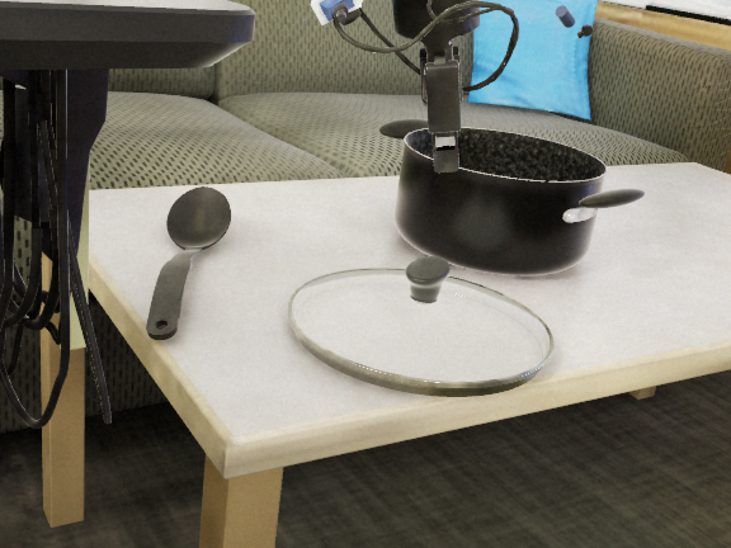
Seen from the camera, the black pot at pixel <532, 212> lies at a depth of 94cm.
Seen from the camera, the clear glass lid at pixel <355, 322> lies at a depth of 76cm.
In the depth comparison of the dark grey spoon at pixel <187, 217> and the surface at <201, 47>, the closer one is the surface at <201, 47>.
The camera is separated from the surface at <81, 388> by 112cm.
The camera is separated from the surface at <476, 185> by 93cm.
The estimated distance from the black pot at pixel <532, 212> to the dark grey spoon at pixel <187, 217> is 36cm.
